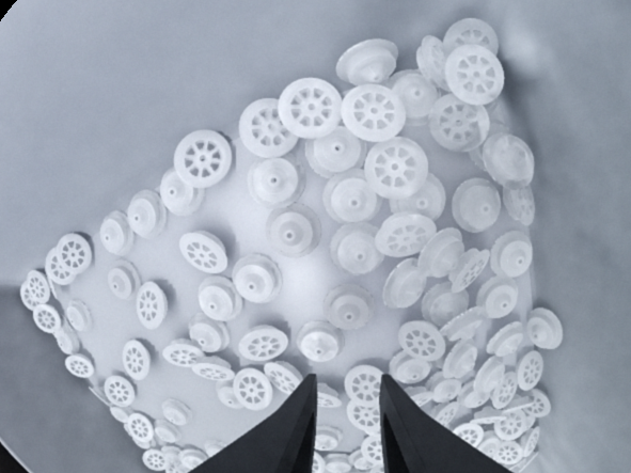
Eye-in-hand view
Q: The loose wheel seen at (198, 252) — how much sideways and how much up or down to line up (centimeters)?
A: 7.5 cm left, then 4.1 cm up
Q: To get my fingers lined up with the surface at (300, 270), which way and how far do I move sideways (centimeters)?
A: 2.5 cm left
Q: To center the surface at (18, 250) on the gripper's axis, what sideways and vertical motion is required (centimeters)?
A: 22.1 cm left, then 5.7 cm up
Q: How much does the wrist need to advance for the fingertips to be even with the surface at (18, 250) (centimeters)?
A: 2.4 cm
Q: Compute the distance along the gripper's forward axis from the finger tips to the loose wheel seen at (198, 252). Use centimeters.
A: 4.5 cm
